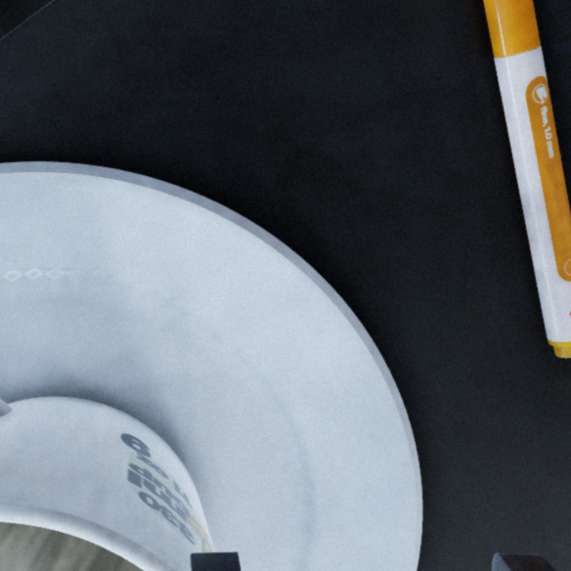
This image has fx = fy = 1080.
The estimated depth of point [484, 530] from the camera is 0.293 m.
The depth of the marker at [513, 70] is 0.253 m.
The camera's distance to point [385, 500] comes out to 0.275 m.
